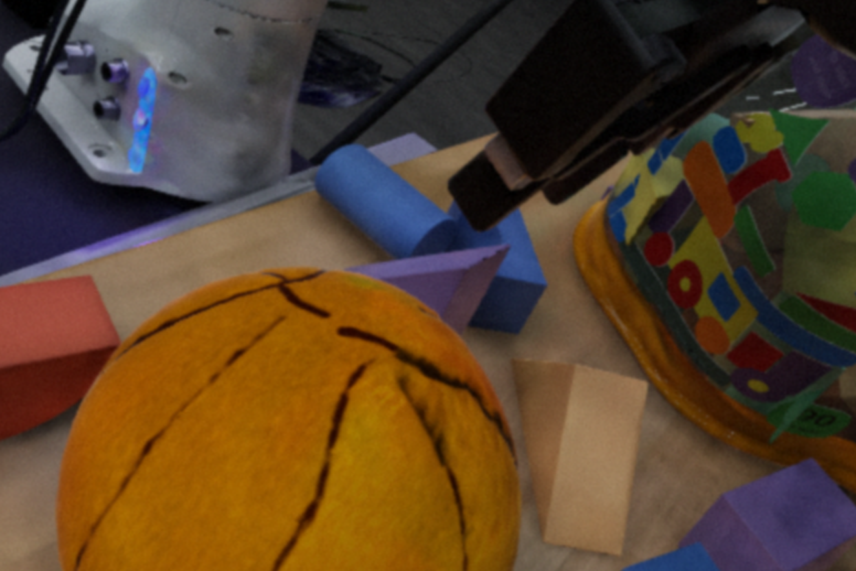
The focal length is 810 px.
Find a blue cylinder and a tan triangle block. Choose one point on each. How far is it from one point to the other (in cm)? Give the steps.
Blue cylinder: at (405, 229), depth: about 42.7 cm
Tan triangle block: at (564, 432), depth: about 34.4 cm
Offset in the image plane: about 11.1 cm
Depth offset = 42.7 - 34.4 = 8.3 cm
Straight-line distance = sqrt(offset in the image plane^2 + depth offset^2) = sqrt(11.1^2 + 8.3^2) = 13.9 cm
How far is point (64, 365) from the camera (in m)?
0.271
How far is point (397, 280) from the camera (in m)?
0.361
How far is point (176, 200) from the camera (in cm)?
59.0
